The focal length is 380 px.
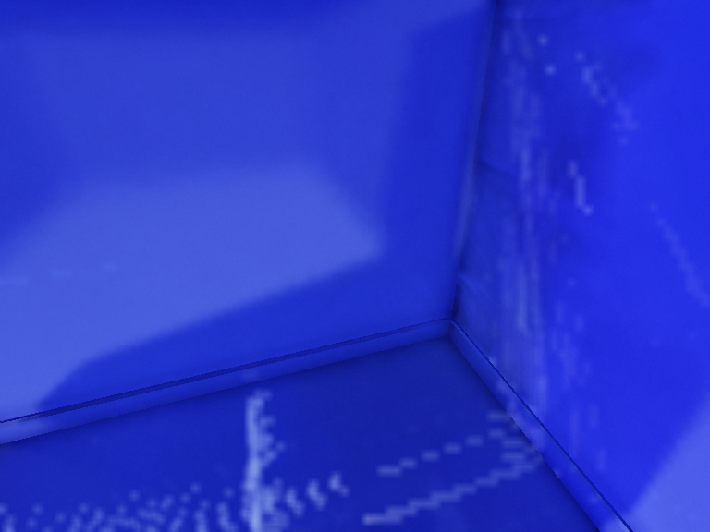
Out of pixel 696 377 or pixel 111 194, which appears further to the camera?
pixel 111 194

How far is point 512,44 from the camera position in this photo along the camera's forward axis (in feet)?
0.409

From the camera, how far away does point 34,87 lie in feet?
0.340

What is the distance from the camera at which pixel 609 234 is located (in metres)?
0.102

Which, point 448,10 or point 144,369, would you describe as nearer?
point 448,10

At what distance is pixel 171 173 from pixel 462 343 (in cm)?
14.5

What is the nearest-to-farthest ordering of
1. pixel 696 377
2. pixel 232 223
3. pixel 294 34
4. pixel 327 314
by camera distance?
pixel 696 377 < pixel 294 34 < pixel 232 223 < pixel 327 314

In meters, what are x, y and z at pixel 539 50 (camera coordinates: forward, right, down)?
(0.114, 0.056, -0.066)

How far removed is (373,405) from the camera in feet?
0.522

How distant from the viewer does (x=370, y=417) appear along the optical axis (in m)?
0.154

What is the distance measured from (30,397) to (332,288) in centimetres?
12.6

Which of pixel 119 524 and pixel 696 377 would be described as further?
pixel 119 524

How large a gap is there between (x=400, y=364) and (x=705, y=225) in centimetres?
12.5

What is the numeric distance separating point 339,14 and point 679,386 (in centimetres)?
13.8

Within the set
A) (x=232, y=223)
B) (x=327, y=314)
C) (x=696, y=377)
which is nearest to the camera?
(x=696, y=377)

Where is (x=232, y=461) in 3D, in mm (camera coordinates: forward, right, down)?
(140, -46, 73)

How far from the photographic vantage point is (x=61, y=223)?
12.2 centimetres

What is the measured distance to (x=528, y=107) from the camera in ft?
0.402

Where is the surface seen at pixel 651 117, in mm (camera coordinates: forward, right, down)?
(87, 69, -34)

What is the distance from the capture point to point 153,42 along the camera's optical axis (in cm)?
10.6

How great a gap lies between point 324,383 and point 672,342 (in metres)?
0.125

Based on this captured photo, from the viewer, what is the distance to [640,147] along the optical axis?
9.1cm

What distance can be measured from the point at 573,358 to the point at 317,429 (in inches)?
3.82
